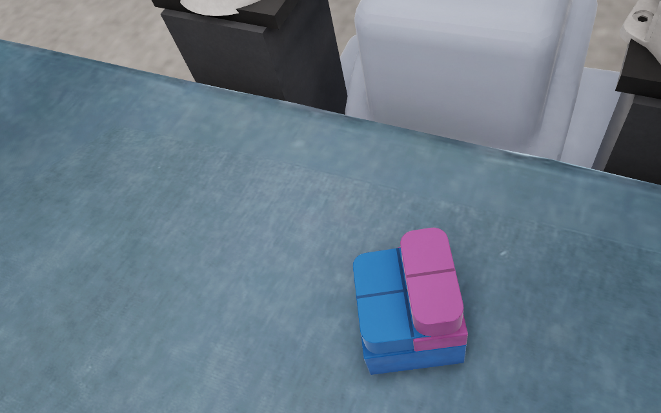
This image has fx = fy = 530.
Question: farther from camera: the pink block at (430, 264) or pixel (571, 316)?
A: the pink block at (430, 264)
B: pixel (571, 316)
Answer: B: pixel (571, 316)

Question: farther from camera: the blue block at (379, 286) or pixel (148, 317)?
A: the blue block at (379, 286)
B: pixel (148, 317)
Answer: B: pixel (148, 317)

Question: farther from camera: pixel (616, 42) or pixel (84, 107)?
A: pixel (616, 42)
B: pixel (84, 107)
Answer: A: pixel (616, 42)

